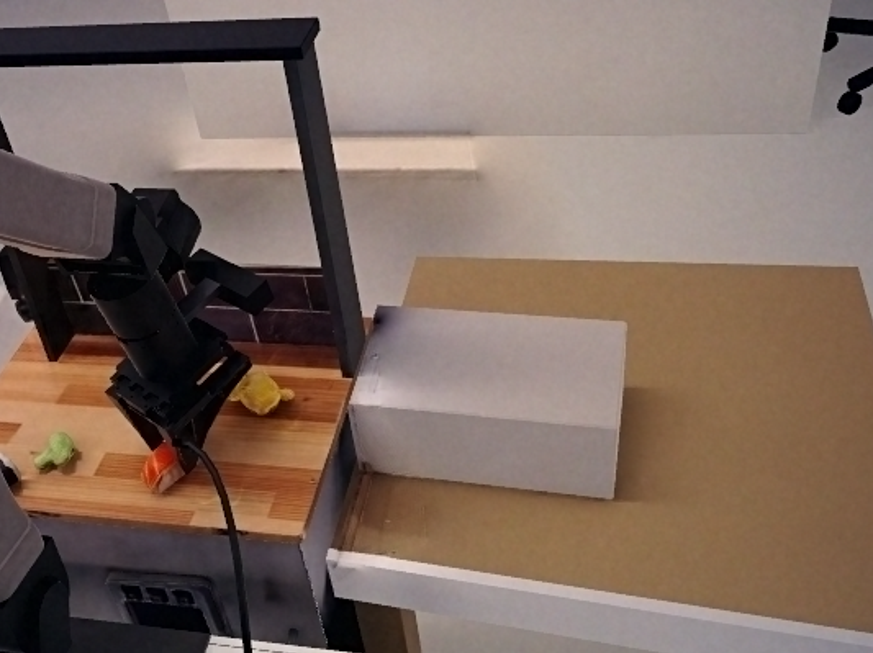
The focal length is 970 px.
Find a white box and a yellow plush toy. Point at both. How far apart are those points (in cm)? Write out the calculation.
White box: at (562, 431), depth ~ 93.3 cm
Yellow plush toy: at (259, 390), depth ~ 93.8 cm
Gap across the image ~ 29.3 cm
Depth gap = 93.8 - 93.3 = 0.5 cm
Straight-line distance = sqrt(gap across the image**2 + depth gap**2) = sqrt(29.3**2 + 0.5**2) = 29.3 cm
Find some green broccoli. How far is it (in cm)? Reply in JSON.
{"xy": [58, 450], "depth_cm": 92.2}
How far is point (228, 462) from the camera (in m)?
0.917
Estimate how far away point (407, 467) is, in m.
1.025
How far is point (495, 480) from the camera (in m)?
1.003
